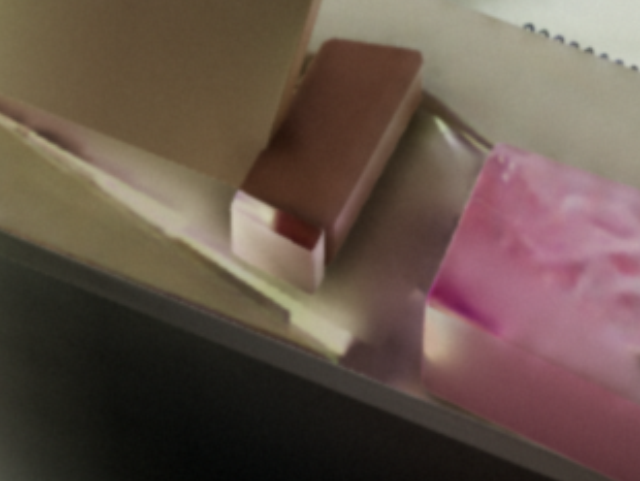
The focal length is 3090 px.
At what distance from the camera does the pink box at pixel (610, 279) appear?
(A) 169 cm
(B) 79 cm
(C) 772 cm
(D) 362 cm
(B) 79 cm
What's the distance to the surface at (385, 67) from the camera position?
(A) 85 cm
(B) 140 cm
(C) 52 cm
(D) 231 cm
(A) 85 cm
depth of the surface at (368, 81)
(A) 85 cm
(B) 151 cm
(A) 85 cm
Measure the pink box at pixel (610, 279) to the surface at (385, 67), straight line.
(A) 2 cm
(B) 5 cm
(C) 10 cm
(C) 10 cm
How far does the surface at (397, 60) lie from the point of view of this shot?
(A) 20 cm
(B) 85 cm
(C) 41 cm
(B) 85 cm
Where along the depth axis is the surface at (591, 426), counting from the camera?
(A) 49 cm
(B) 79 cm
(B) 79 cm
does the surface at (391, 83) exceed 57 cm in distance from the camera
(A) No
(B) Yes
(B) Yes
